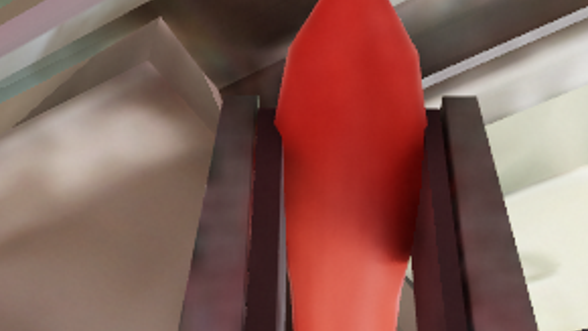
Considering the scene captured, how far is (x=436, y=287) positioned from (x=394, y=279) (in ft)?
0.093

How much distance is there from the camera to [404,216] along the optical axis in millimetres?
125

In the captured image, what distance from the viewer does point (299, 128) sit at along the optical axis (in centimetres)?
11.6

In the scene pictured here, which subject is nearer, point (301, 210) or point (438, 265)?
point (438, 265)

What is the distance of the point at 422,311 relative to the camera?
0.397ft

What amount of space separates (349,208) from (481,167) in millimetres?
17

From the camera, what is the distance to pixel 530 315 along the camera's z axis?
0.100 metres

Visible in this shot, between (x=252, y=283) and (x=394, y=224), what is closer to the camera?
(x=252, y=283)

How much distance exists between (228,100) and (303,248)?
22 millimetres

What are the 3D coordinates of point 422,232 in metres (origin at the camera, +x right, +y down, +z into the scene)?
(0.015, 0.008, 0.121)

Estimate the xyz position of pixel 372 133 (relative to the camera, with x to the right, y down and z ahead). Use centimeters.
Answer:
(0.9, -0.4, 11.4)

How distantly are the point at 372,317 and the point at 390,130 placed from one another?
35 mm

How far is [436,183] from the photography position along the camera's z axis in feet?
0.368

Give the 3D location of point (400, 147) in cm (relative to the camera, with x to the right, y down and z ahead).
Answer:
(1.2, -0.2, 11.7)

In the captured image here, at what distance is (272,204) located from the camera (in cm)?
11.1

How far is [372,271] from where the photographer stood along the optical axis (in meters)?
0.132

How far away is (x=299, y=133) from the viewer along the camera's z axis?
0.116 metres

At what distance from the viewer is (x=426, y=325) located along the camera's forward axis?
0.117m

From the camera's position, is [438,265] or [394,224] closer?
[438,265]

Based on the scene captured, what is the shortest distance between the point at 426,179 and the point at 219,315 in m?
0.030
